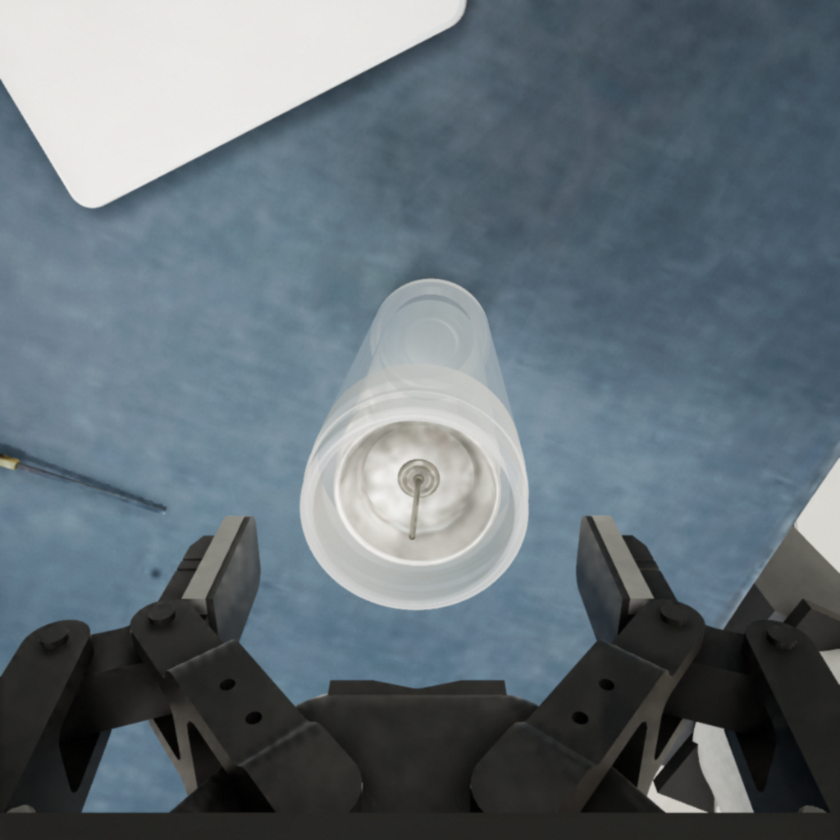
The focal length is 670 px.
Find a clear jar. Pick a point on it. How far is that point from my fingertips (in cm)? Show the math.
Where the fingertips would meet: pixel (418, 533), depth ≈ 18.3 cm
Clear jar: pixel (391, 372), depth ≈ 19.1 cm
Ahead = object depth - fingertip depth = 19.1 - 18.3 = 0.8 cm
Right of the fingertips ≈ -0.8 cm
Down from the fingertips ≈ -4.5 cm
Distance = sqrt(ahead^2 + right^2 + down^2) = sqrt(0.8^2 + (-0.8)^2 + (-4.5)^2) = 4.6 cm
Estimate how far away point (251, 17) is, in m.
0.293
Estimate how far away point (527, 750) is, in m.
0.094
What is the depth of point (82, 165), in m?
0.316
